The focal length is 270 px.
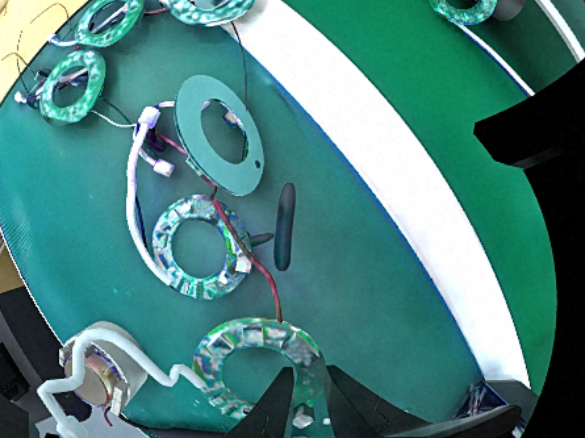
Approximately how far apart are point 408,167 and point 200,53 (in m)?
0.143

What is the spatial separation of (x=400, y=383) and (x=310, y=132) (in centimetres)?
17.4

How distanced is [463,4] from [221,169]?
252 mm

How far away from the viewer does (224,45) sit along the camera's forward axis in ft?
0.447

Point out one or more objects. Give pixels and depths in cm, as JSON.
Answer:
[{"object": "green ring board", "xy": [292, 343], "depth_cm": 9.2}, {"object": "yellow sheet", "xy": [54, 28], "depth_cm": 12.4}, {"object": "ring circuit board", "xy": [193, 94], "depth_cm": 9.6}]

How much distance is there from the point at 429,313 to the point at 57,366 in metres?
0.351

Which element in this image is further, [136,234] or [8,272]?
[8,272]

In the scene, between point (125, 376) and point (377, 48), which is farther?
point (377, 48)

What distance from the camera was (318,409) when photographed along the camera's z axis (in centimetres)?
14.8

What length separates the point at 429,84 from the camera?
147mm

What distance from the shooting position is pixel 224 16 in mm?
120

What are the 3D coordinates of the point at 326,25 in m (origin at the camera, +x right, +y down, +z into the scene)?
(0.024, -0.129, 0.145)

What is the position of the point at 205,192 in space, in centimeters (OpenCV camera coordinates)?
(-4.7, -1.5, 13.9)

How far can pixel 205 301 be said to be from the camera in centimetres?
14.2

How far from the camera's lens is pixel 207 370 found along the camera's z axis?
0.097m

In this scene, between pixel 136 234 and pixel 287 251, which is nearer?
pixel 287 251

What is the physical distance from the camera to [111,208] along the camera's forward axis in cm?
13.7

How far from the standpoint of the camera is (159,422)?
144 millimetres
